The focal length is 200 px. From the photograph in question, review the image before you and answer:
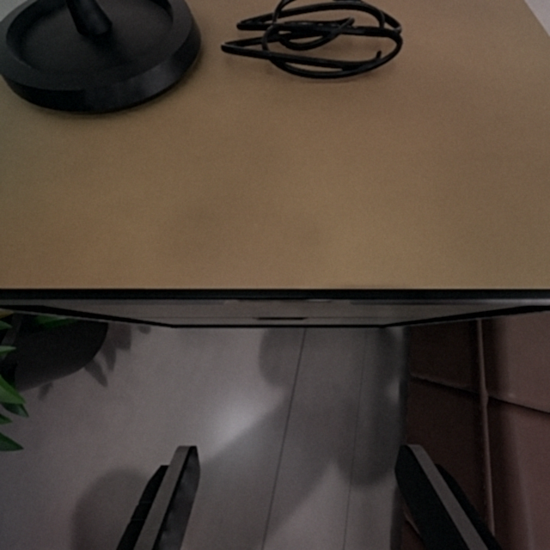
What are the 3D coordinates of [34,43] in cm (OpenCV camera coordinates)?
(-19.1, -18.4, 15.9)

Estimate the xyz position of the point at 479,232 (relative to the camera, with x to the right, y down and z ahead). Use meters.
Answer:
(0.128, -0.026, 0.125)

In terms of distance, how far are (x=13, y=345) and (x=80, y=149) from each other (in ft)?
1.045

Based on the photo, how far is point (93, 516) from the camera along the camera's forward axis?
1.218ft

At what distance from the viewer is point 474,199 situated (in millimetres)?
132

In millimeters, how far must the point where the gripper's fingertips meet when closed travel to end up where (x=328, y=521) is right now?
479

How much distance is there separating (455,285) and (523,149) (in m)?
0.129

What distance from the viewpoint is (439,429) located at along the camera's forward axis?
0.309 m

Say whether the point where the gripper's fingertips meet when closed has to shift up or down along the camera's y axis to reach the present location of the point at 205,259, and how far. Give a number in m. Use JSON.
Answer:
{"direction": "up", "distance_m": 0.086}

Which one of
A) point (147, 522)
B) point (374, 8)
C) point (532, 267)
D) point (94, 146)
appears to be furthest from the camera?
point (374, 8)

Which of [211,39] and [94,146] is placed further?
[211,39]

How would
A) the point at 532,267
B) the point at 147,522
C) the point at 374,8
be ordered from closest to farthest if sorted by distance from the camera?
1. the point at 147,522
2. the point at 532,267
3. the point at 374,8

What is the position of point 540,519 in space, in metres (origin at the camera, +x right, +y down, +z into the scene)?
(0.263, 0.242, 0.198)

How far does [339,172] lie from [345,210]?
3.1cm

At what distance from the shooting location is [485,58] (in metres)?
0.178

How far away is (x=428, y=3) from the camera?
0.673 ft

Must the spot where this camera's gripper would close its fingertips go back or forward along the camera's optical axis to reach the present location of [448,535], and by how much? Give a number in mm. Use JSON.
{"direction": "back", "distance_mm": 31}

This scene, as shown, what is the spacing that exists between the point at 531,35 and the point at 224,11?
294mm

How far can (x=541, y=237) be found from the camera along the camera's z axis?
124mm

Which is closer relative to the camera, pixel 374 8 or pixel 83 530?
pixel 374 8

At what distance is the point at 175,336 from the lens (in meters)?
0.469

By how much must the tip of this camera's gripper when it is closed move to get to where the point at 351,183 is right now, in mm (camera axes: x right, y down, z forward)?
(42, -139, 44)

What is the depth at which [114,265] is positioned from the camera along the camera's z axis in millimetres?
117

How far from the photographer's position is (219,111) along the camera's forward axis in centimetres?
15.6

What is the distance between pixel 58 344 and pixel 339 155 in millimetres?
510

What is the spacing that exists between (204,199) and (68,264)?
8.8 cm

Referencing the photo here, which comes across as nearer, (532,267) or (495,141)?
(532,267)
